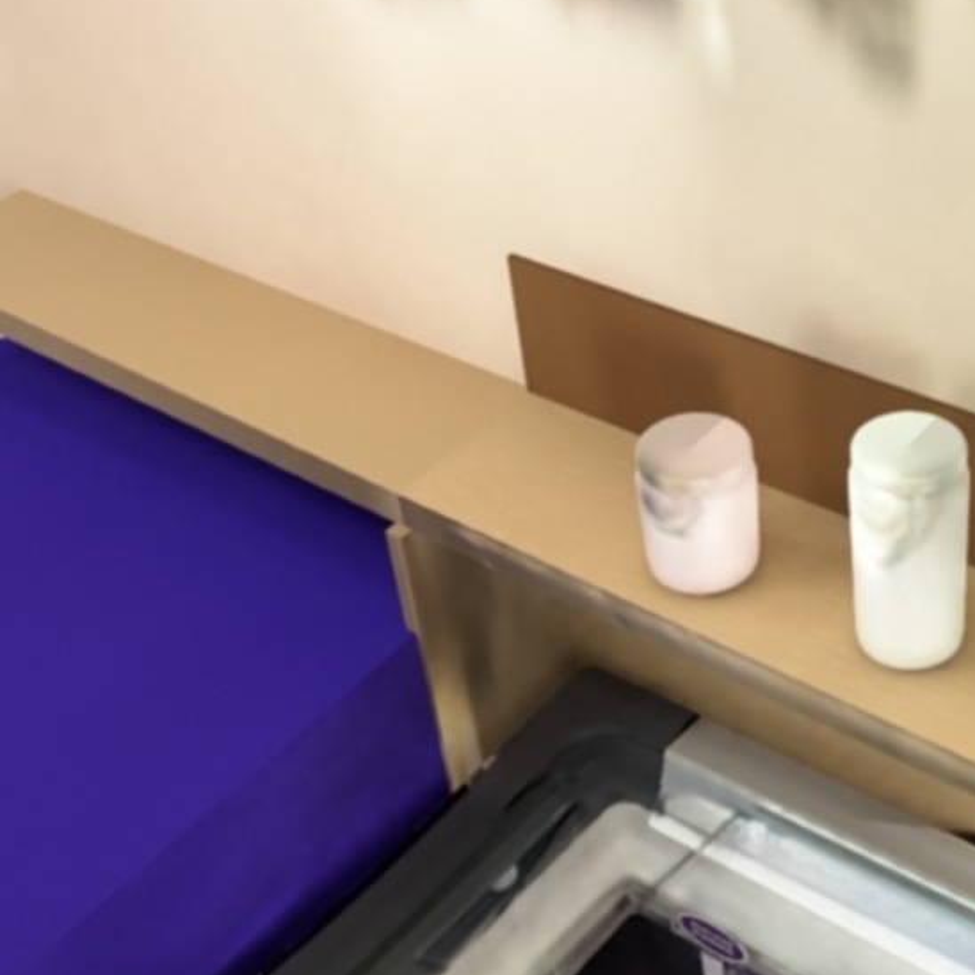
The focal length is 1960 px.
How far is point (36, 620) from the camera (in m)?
1.609
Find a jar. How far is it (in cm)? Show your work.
Location: (676, 458)
Edge pixels: (688, 413), (708, 592)
Span in pixels = √((708 - 688)² + (592 - 413)²) = 180 px
Real span ≈ 12.5 cm
Distance = focal length · real span / span in pixels = 1960 · 12.5 / 180 = 136.1 cm
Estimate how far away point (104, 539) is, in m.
1.686
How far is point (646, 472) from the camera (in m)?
1.322
